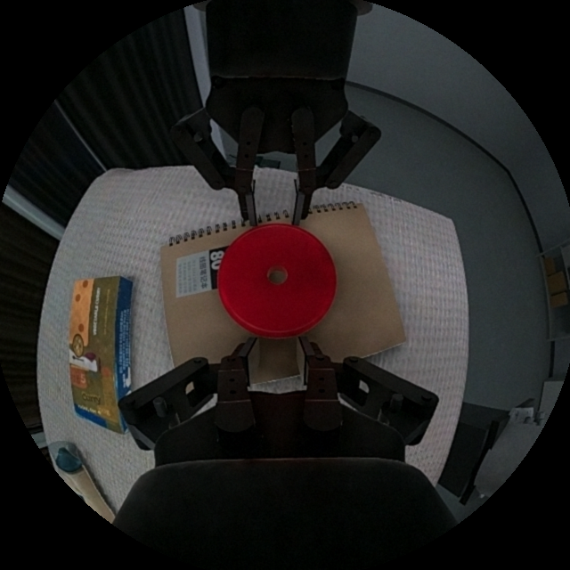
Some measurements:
Q1. Say the depth of the spot at pixel 91,361. Give it in cm.
A1. About 12.6 cm from the camera.

Q2. Say the depth of the red round disc at 256,255. Give it in cm.
A2. About 15.9 cm from the camera.

Q3. Say the depth of the spot at pixel 207,275. Give it in cm.
A3. About 16.9 cm from the camera.

Q4. Say the depth of the spot at pixel 291,253. Give it in cm.
A4. About 16.1 cm from the camera.

Q5. Say the depth of the spot at pixel 192,134. Give it in cm.
A5. About 9.2 cm from the camera.

Q6. Say the depth of the spot at pixel 123,274. Give it in cm.
A6. About 17.7 cm from the camera.

